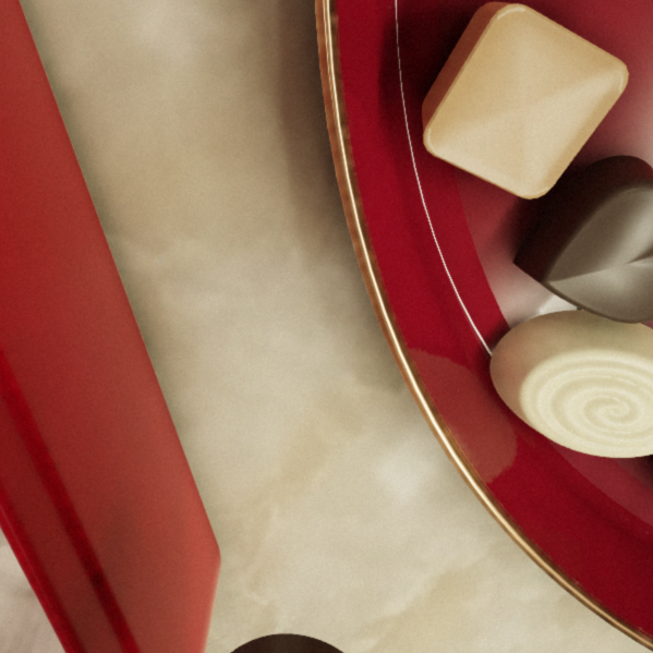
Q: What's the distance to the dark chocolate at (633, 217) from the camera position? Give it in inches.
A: Somewhere near 4.6 in.
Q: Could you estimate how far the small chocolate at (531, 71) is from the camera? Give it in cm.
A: The camera is 10.4 cm from the small chocolate at (531, 71).
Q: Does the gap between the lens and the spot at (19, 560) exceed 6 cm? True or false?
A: true
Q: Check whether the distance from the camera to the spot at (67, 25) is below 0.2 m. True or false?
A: true
